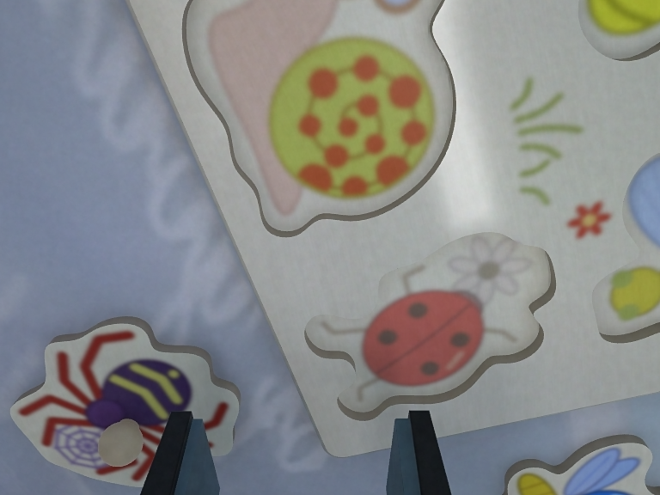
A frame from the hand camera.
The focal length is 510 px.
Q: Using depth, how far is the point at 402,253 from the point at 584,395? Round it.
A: 0.07 m
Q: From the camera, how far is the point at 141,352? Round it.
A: 0.14 m
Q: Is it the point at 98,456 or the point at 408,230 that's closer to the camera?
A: the point at 408,230
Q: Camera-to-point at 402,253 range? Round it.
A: 0.12 m
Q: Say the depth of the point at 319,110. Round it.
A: 0.11 m
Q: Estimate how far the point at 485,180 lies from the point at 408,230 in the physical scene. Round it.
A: 0.02 m
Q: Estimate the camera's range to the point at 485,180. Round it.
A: 0.11 m
